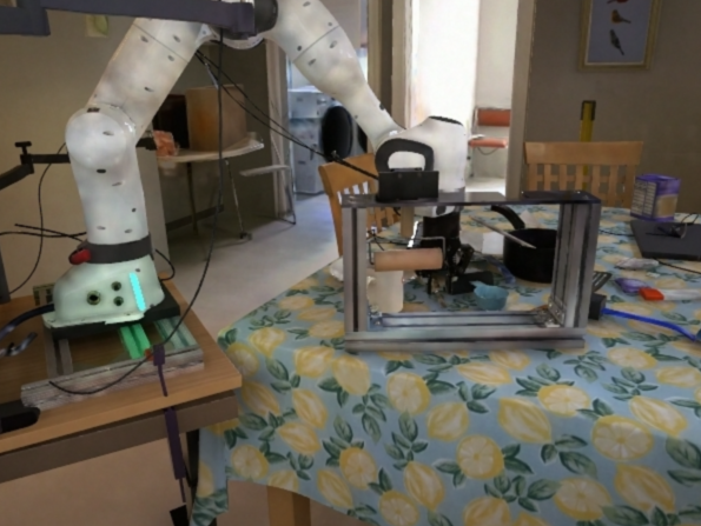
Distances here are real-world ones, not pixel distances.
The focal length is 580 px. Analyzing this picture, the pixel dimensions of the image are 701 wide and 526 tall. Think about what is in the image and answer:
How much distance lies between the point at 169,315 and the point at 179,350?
0.15 metres

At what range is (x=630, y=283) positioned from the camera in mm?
1290

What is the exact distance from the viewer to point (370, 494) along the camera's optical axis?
1.04 m

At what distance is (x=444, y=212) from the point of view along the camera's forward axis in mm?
1107

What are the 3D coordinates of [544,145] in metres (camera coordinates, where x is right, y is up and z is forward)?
(0.739, 0.448, 2.208)

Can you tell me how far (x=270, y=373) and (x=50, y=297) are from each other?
499 mm

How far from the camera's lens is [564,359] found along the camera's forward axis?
38.82 inches

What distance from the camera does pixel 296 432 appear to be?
3.590ft

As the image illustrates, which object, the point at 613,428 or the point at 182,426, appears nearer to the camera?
the point at 613,428

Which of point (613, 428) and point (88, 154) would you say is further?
point (88, 154)

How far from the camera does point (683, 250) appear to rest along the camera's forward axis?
1482mm

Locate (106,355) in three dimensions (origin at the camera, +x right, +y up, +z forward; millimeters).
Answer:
(-446, -170, 1073)

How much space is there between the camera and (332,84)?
1.07m

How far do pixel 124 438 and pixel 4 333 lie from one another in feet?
0.89

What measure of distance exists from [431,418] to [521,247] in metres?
0.53

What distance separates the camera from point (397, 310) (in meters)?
1.18
